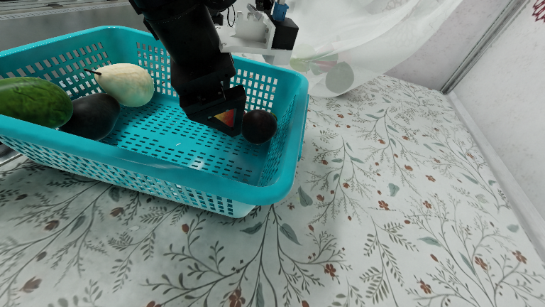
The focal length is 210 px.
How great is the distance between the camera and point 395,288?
0.24 m

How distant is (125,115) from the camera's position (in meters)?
0.35

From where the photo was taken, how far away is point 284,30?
23.2cm

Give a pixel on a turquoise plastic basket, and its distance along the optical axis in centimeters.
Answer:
(49, 146), 16.6 centimeters

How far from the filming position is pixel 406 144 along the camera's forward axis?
45.3 cm

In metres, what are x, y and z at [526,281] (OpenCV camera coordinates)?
(0.329, 0.166, 0.272)

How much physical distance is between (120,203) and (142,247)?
2.58 inches

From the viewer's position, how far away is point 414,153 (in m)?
0.43

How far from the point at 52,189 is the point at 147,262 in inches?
5.99

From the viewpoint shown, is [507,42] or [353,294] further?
[507,42]

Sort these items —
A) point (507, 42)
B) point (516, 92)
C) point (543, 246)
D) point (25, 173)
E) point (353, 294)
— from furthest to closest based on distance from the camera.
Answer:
point (507, 42) → point (516, 92) → point (543, 246) → point (25, 173) → point (353, 294)

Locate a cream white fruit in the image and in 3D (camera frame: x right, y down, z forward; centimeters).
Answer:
(120, 85), at (-22.8, -10.2, 31.6)

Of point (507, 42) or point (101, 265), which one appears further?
point (507, 42)

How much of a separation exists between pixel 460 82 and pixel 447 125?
1.005 ft

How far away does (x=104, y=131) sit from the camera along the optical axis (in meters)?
0.29

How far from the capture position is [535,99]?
0.45 m

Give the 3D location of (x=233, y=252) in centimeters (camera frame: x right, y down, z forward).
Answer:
(-4.3, 10.9, 23.2)

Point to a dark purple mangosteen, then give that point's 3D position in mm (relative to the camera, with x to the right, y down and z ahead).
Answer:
(260, 129), at (-19, -37, 323)

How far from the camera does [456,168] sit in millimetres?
423

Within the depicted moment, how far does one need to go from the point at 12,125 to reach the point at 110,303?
16.7 centimetres
